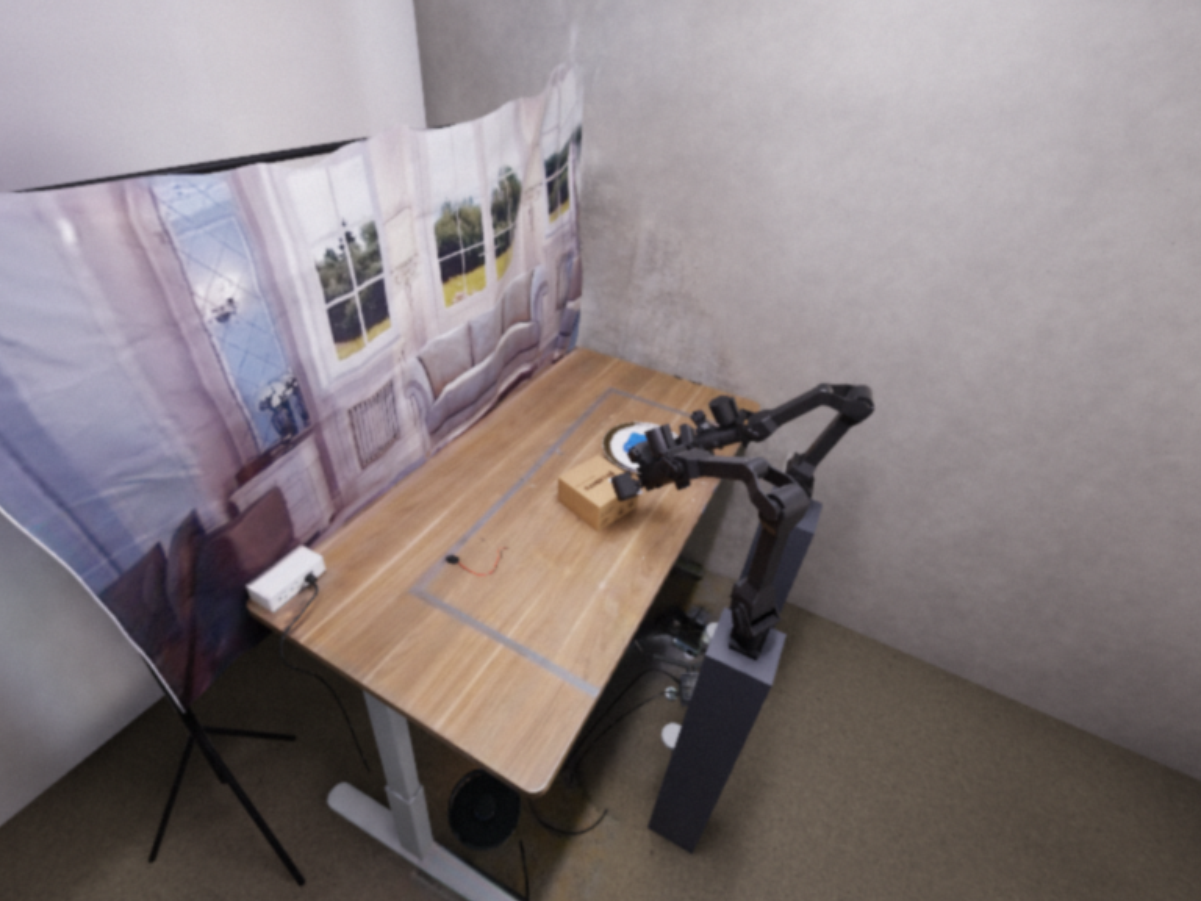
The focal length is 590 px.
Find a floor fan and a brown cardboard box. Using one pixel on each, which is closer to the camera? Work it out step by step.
Floor fan: pixel (474, 822), depth ≈ 166.1 cm
Brown cardboard box: pixel (577, 496), depth ≈ 148.1 cm
Comparison: 148.1 < 166.1
Answer: brown cardboard box
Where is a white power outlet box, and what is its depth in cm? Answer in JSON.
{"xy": [297, 567], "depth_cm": 126.5}
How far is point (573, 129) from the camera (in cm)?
180.5
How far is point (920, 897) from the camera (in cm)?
164.0
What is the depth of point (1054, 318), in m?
1.53
